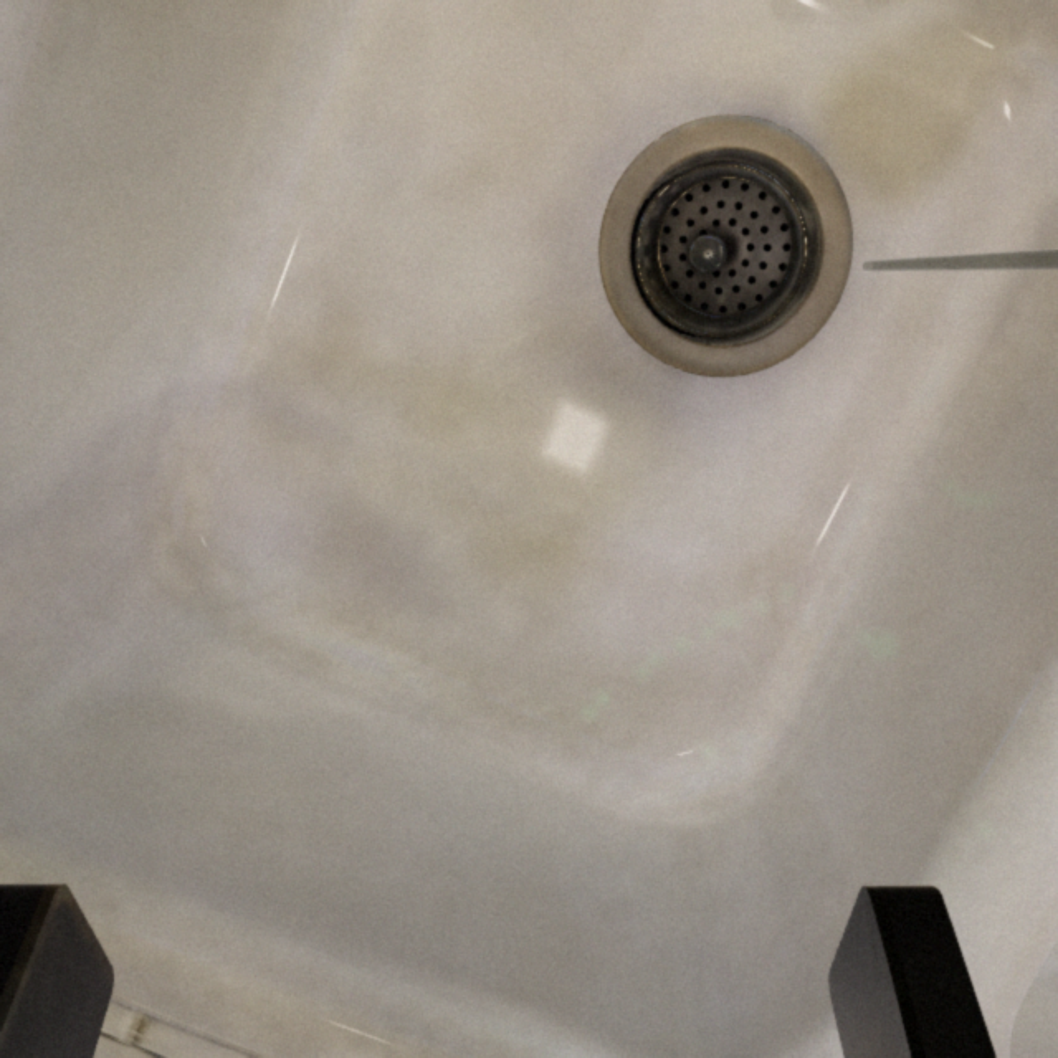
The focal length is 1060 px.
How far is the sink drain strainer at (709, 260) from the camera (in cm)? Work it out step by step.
Actual size ≈ 8.2 cm
Edge pixels: (658, 312), (785, 186)
Size in the image = √((785 − 658)² + (312 − 186)²) = 179 px
Depth = focal length × actual size / size in the image = 1060 × 8.2 / 179 = 48.6 cm
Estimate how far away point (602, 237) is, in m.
0.480
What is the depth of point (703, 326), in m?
0.526
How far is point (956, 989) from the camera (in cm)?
10.0
